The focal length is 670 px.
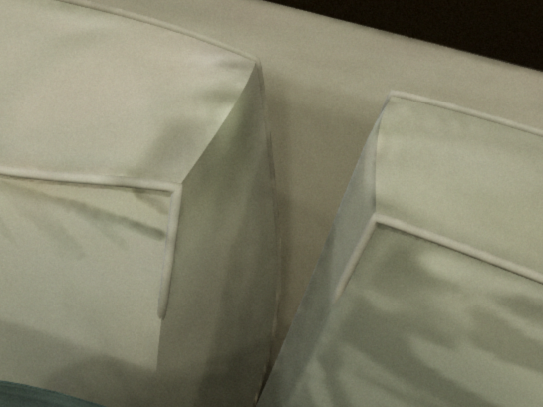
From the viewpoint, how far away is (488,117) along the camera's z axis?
13.67 inches

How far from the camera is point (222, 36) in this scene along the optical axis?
50.3 cm

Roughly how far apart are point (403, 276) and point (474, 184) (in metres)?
0.06

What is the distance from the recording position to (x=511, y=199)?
12.70 inches

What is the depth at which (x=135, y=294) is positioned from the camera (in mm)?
334

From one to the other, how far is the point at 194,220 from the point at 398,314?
112 mm

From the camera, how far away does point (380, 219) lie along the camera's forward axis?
312 mm

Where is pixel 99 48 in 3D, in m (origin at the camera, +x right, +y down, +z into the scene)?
(-0.091, -0.082, 0.355)

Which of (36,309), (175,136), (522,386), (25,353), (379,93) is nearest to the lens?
(175,136)

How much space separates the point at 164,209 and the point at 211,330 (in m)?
0.13

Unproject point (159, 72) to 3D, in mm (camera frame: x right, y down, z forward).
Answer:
(-56, -67, 340)

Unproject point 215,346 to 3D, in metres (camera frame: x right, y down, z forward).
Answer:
(-0.035, 0.091, 0.425)

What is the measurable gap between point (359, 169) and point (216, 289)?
0.11m

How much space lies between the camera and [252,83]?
351 millimetres

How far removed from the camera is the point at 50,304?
35.7 centimetres

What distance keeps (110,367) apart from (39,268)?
7.3cm

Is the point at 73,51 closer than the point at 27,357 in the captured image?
Yes

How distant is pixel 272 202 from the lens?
17.42 inches

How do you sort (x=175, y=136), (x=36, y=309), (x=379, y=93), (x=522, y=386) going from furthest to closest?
(x=379, y=93) > (x=36, y=309) > (x=522, y=386) > (x=175, y=136)

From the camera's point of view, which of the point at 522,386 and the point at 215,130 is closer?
the point at 215,130

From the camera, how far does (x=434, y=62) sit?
511mm

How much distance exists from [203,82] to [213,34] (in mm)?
182

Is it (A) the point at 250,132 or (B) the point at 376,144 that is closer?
(B) the point at 376,144
